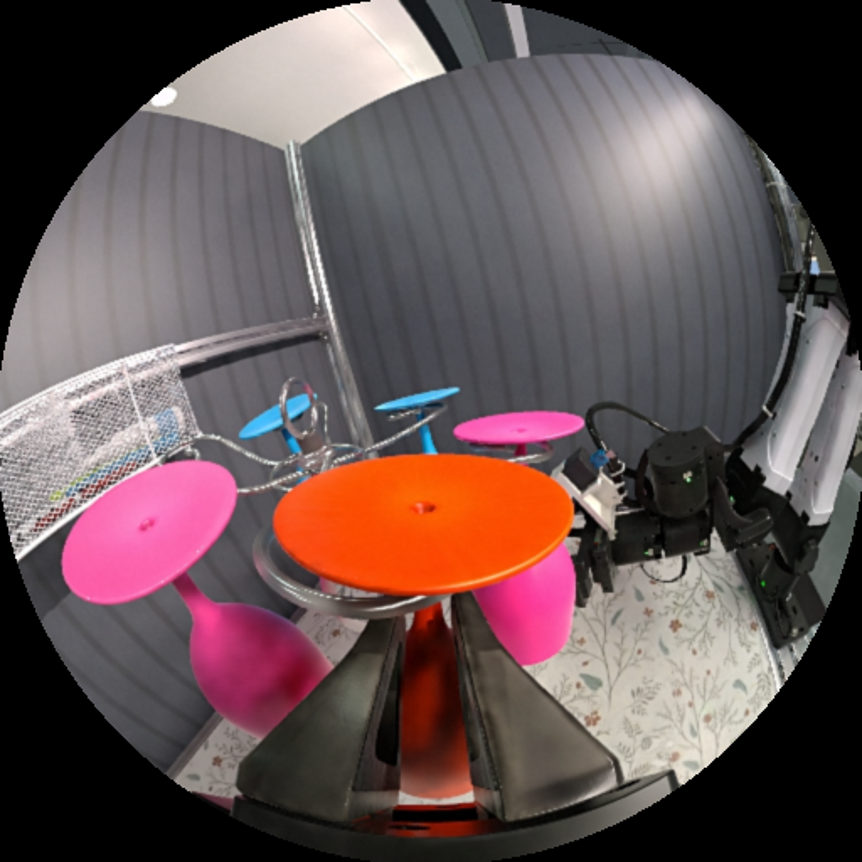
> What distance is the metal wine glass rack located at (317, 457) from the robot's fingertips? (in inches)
4
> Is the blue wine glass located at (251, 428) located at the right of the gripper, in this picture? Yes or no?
no
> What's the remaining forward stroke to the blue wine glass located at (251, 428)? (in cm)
14
